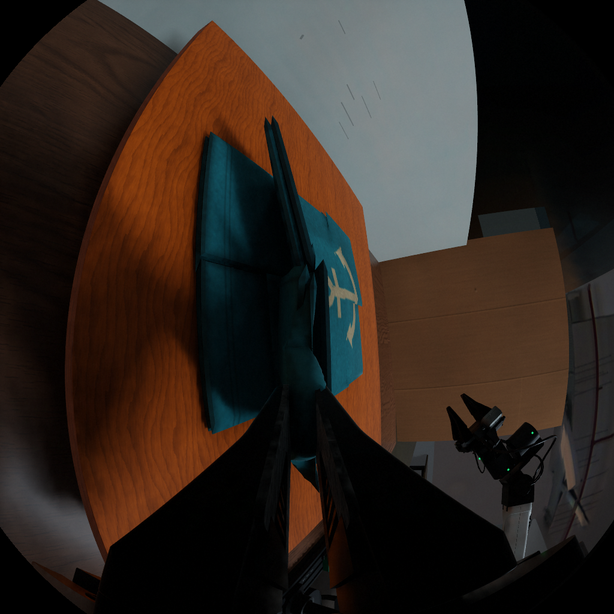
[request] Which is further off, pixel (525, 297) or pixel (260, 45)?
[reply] Pixel (525, 297)
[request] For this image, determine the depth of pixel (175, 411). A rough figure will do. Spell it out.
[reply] Ten centimetres
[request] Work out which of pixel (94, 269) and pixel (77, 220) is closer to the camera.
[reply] Pixel (94, 269)
